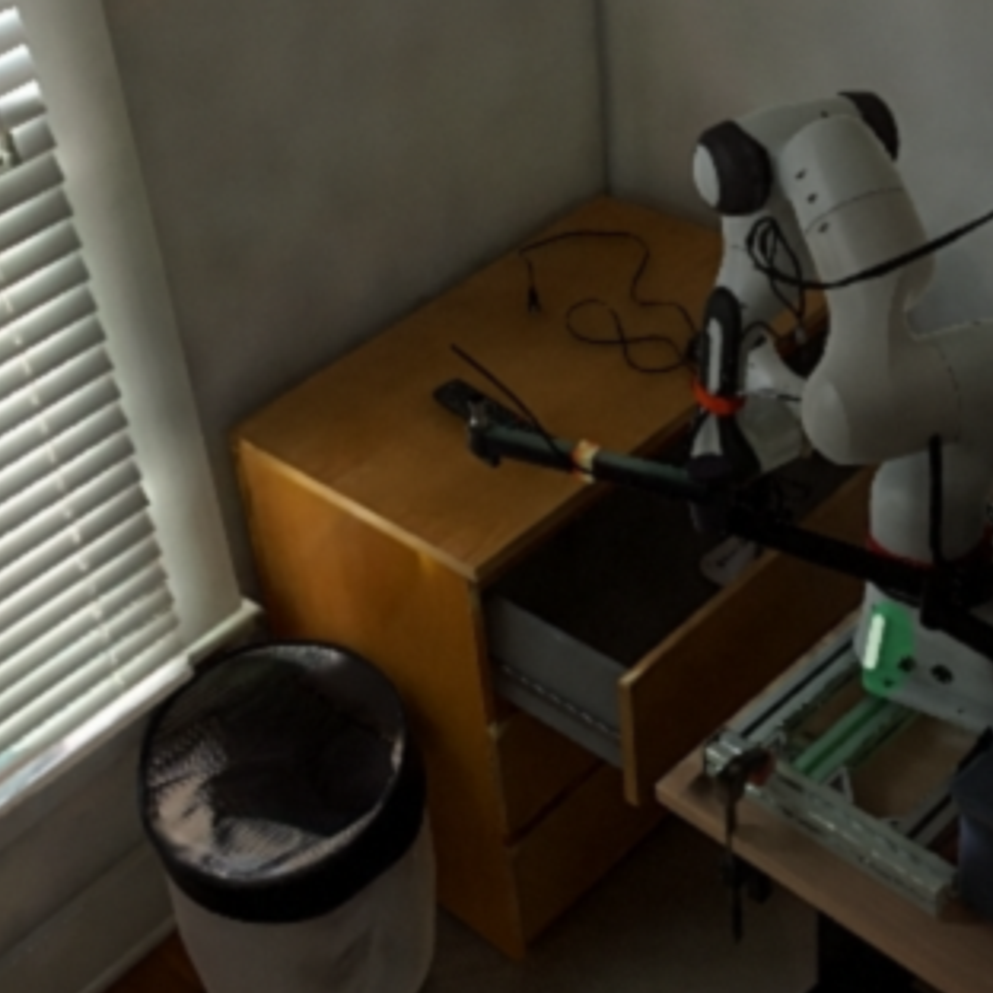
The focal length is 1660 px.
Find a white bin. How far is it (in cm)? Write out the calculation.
Location: (373, 927)
Opposite edges: (202, 980), (432, 853)
Apparent span = √((432 - 202)² + (980 - 853)²) = 263 px
Real span ≈ 36.6 cm
Distance = focal length × real span / apparent span = 1660 × 36.6 / 263 = 231.0 cm
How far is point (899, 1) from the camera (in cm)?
221.6
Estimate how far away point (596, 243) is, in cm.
259.1
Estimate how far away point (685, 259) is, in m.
2.51
